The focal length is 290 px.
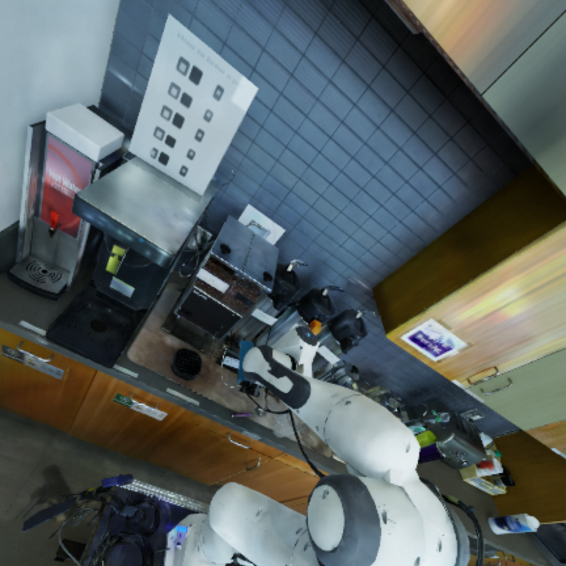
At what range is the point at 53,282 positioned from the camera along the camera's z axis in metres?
0.851

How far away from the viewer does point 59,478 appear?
1.068 meters

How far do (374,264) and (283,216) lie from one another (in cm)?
42.3

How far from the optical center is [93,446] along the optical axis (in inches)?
49.17

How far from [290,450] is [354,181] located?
1004 millimetres

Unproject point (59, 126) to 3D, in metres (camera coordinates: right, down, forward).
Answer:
(-0.533, -0.352, 0.682)

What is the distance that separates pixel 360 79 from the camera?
975 millimetres

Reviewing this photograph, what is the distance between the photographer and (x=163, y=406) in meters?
0.945

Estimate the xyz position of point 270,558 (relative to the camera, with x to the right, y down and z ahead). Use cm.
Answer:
(-2.2, 46.2, 40.5)

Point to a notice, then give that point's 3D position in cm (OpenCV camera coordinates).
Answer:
[182,109], at (-25.4, -39.4, 75.1)

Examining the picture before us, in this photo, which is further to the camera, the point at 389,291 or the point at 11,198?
the point at 389,291

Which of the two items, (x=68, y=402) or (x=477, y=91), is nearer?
(x=477, y=91)

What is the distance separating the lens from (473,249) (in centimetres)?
105.8

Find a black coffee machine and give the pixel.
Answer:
(118, 203)

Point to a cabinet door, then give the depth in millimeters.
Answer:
(194, 444), 1123 millimeters

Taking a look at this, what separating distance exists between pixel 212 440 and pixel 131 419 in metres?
0.348

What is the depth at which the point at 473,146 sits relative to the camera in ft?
3.520

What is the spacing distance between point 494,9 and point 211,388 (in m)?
1.105

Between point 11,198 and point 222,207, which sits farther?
point 222,207

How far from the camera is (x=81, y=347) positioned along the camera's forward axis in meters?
0.781
